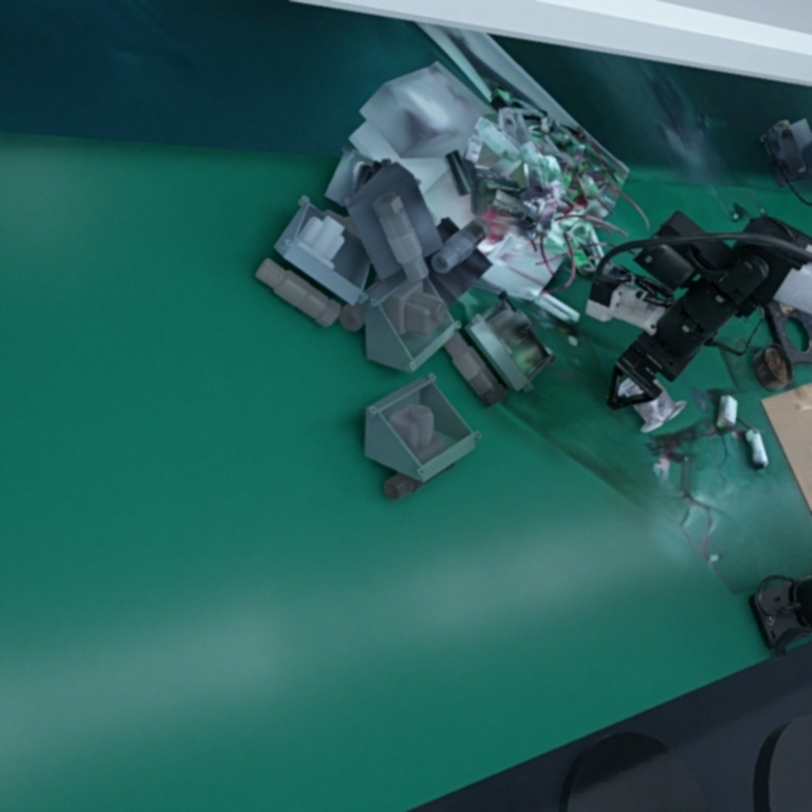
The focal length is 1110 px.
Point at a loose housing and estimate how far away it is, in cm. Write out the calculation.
Pixel: (411, 447)
Edges: (375, 459), (454, 408)
Size in the image = sqrt((454 - 375)^2 + (459 - 408)^2) = 94 px
Actual size ≈ 9.8 cm
Depth = focal length * actual size / size in the image = 1110 * 9.8 / 94 = 115.7 cm
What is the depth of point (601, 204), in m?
1.403
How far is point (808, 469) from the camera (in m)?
1.564
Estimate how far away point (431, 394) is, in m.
1.138
